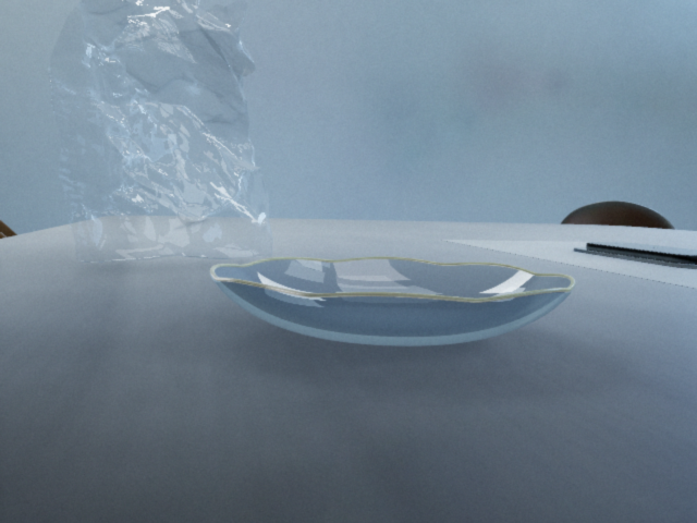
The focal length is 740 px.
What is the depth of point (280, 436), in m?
0.182
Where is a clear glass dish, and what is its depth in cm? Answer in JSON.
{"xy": [387, 305], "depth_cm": 24.6}
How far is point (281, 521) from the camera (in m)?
0.134
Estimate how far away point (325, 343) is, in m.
0.299
